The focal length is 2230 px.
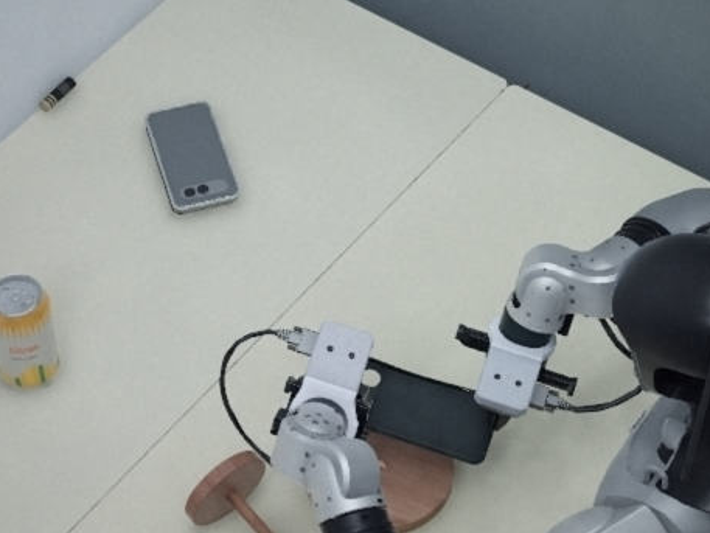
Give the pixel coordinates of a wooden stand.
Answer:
(218, 499)

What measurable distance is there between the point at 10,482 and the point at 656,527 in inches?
27.54

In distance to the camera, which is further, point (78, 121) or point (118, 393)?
point (78, 121)

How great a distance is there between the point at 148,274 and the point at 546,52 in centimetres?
56.6

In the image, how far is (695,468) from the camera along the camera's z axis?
69.75 inches

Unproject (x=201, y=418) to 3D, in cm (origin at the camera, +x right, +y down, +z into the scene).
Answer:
(-15.3, 15.1, 221.3)

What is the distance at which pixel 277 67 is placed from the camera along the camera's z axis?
99.71 inches

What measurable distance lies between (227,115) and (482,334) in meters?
0.530

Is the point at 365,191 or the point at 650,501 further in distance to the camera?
the point at 365,191

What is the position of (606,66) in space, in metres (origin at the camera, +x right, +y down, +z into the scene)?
(0.286, -0.227, 2.535)

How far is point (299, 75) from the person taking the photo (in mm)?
2524

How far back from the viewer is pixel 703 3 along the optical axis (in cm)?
237.5

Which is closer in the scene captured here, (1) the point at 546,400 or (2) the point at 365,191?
(1) the point at 546,400

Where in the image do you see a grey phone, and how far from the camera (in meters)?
[185, 179], 2.395 meters

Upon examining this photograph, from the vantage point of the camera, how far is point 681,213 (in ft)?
6.675

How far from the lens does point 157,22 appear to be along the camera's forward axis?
2.584m

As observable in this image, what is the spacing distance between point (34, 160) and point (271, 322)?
0.352 metres

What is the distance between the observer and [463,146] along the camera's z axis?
2447mm

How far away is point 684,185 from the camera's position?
94.66 inches
